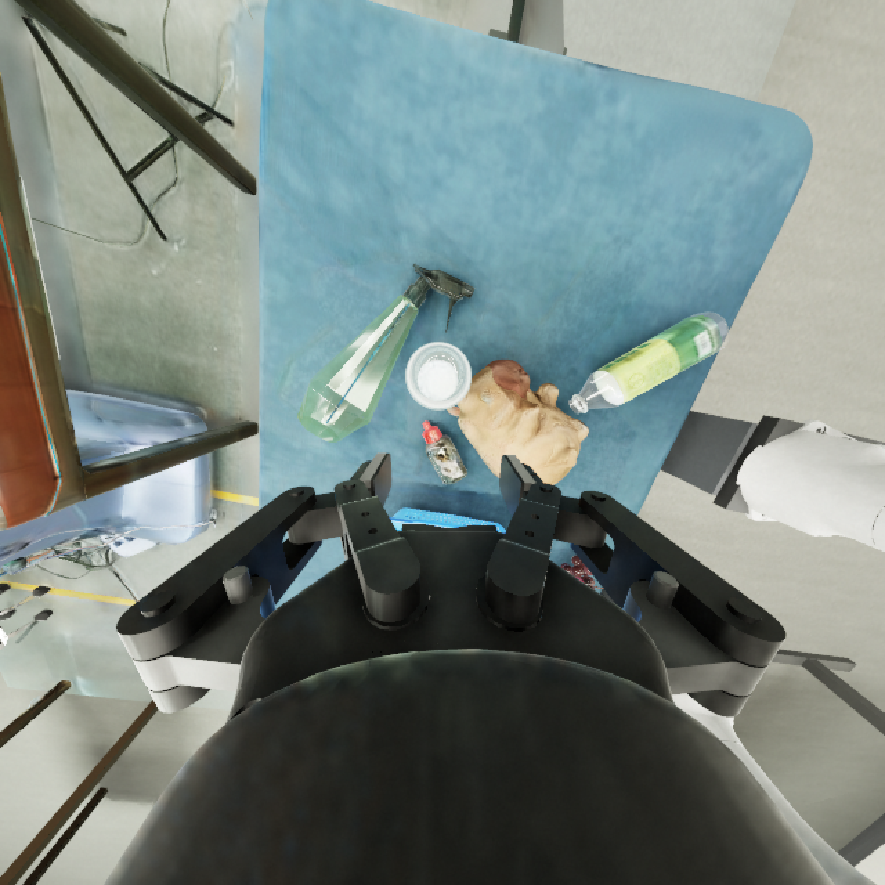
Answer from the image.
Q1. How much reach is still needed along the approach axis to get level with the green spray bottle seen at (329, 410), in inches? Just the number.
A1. 8.3

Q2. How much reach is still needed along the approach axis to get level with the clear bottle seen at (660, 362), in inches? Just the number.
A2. 9.3

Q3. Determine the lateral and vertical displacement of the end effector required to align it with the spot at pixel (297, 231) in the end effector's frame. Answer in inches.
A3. left by 8.0, then up by 8.8

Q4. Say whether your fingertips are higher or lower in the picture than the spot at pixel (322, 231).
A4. lower

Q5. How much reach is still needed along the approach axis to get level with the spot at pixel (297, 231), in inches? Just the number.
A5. 11.8

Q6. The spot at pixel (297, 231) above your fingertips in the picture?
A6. yes

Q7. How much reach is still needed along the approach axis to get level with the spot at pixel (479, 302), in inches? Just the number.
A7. 11.7

